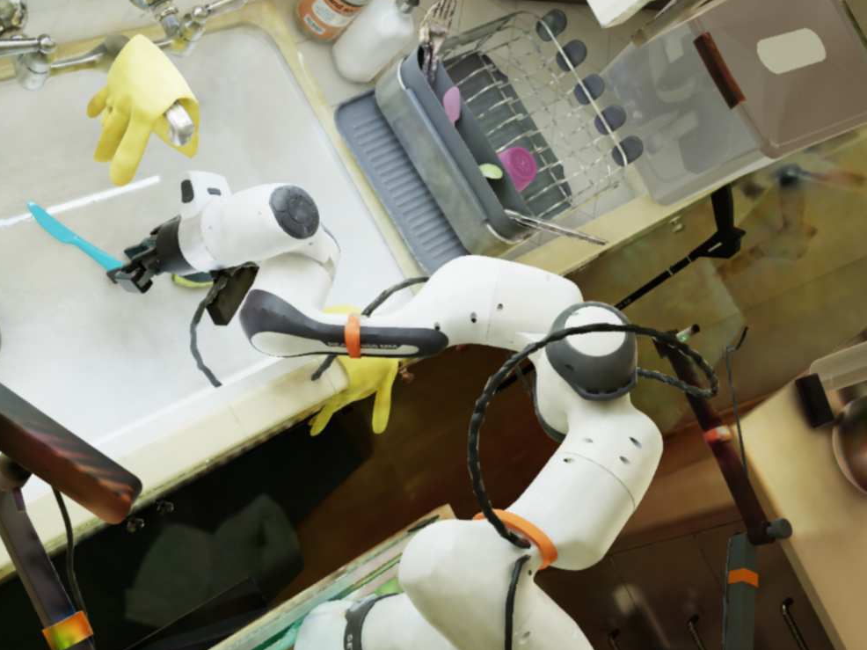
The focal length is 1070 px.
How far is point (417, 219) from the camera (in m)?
1.57
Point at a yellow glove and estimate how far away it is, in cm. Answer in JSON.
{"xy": [150, 83], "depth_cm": 120.3}
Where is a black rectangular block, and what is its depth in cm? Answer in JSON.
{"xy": [824, 412], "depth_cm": 197.6}
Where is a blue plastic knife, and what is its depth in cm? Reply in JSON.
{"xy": [38, 211], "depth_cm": 148.6}
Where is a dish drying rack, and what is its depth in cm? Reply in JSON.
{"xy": [571, 50], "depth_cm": 174.9}
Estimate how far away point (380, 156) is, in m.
1.57
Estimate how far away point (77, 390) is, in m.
1.45
